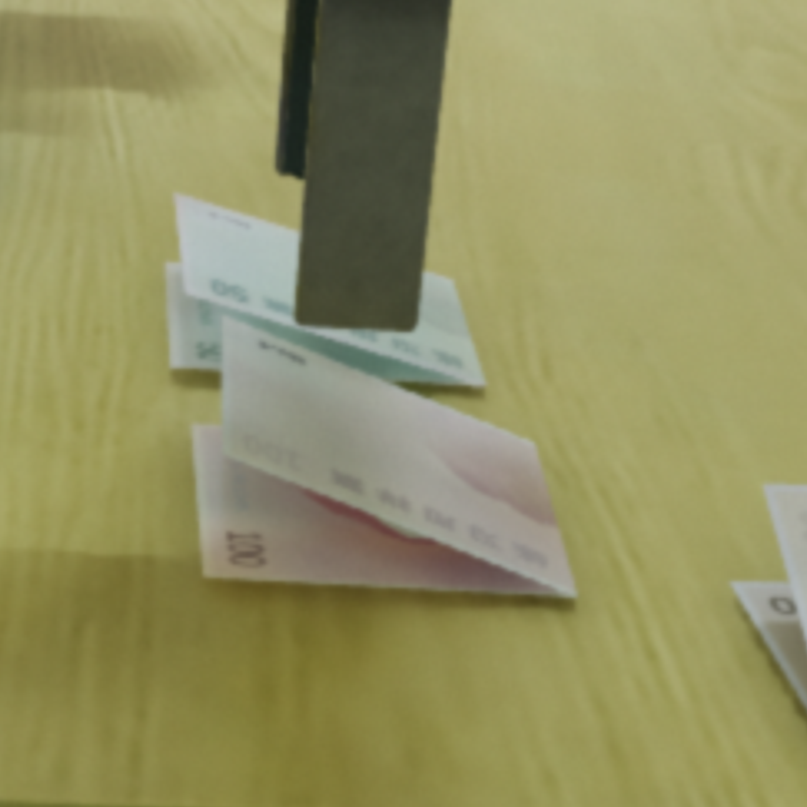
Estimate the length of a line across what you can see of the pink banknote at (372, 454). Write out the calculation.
True span ~ 7.5 cm
Edges: (193, 445), (540, 464)
Span in the image = sqrt((540 - 193)**2 + (464 - 445)**2) = 348 px
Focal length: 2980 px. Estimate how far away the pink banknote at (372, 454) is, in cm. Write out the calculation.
Depth = focal length * true span / span in the image = 2980 * 7.5 / 348 = 64.2 cm
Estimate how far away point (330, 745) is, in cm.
52.7
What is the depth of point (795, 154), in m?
0.87
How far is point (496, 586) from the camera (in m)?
0.58
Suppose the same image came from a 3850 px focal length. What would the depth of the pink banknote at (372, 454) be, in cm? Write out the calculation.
Depth = focal length * true span / span in the image = 3850 * 7.5 / 348 = 83.0 cm
